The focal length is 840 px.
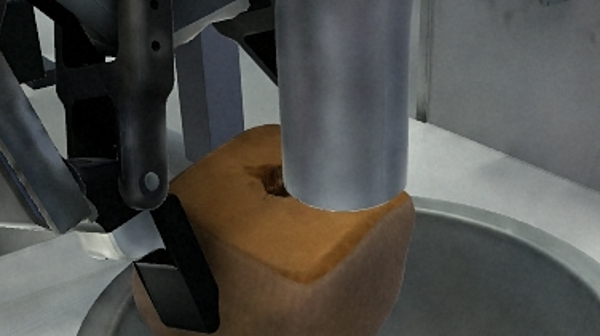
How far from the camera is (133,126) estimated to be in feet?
0.610

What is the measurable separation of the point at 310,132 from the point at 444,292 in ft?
0.641

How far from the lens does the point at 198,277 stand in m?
0.202

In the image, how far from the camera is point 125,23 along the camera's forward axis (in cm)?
18.4

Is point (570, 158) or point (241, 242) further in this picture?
point (570, 158)

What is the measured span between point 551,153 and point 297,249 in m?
0.158

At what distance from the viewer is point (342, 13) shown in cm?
11.0

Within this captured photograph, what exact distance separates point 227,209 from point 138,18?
0.056 m

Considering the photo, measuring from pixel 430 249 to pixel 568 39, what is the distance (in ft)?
0.297

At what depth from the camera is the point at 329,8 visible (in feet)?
0.360

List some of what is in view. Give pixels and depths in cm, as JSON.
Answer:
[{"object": "tap spout", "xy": [324, 107], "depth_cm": 11.6}]

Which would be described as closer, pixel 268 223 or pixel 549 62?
pixel 268 223

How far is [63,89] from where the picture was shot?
0.669ft

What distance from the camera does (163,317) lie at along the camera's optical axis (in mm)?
217

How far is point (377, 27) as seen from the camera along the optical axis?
112mm

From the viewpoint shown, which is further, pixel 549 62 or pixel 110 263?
pixel 549 62

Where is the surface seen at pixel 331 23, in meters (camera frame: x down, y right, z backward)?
(-0.019, 0.004, -0.111)

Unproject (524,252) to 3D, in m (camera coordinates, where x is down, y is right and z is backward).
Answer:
(0.028, 0.074, -0.279)
